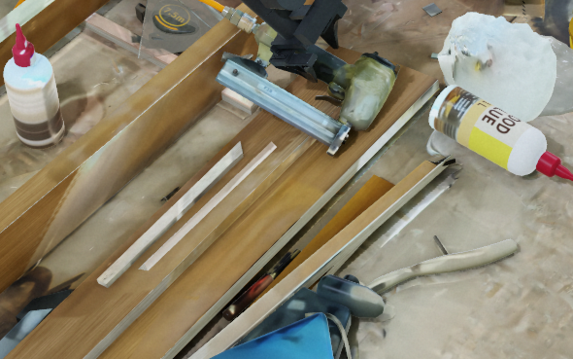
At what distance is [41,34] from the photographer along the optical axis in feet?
8.806

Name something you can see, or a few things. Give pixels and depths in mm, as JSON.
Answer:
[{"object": "olive green nail gun", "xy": [350, 84], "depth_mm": 2556}, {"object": "wide brown board", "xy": [234, 268], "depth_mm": 2396}, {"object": "glue bottle", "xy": [31, 115], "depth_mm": 2542}]

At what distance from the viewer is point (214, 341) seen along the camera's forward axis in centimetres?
230.8

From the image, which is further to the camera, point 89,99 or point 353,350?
point 89,99

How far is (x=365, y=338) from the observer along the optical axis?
7.687ft

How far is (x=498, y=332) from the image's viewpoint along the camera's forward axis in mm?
2339

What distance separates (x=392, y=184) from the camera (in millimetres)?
2503

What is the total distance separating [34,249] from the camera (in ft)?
7.988

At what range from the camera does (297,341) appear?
88.03 inches

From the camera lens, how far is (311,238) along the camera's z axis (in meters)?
2.465

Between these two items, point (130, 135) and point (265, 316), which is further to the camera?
point (130, 135)

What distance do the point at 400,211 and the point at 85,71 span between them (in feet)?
1.939

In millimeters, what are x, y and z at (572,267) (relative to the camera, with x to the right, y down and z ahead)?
(415, 127, 2409)

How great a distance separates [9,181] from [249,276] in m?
0.433

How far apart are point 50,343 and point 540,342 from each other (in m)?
0.685

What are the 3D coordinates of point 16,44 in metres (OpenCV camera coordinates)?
(-0.401, -0.201, 2.475)

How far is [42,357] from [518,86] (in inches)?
32.03
